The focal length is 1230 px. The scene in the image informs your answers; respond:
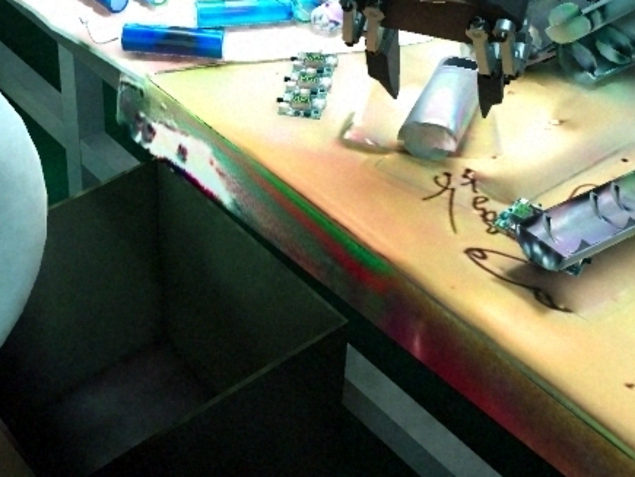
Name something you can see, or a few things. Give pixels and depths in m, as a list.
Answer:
- green circuit board strip (302,95): 0.732 m
- grey handle cover (456,104): 0.701 m

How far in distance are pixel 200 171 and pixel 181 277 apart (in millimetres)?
753

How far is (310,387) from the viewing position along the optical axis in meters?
1.20

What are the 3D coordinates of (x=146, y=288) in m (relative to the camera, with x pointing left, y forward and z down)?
(0.208, 1.497, 0.061)

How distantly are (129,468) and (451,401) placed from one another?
56.3cm

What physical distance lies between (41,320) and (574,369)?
92.5cm

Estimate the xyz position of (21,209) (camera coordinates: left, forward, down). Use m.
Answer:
(0.089, 0.365, -0.009)

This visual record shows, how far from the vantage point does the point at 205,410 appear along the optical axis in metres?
1.09

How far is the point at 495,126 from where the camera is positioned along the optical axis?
72.3 centimetres

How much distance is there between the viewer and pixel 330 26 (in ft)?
2.60

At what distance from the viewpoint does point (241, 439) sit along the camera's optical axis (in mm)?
1162

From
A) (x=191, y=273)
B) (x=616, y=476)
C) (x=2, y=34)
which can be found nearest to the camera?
(x=616, y=476)

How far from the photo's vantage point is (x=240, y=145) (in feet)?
2.28

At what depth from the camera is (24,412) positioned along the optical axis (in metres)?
1.44

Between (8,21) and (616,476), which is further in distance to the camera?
(8,21)

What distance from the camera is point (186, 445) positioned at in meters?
1.10

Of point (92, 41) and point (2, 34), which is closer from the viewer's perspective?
point (92, 41)

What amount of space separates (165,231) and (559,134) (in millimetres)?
798
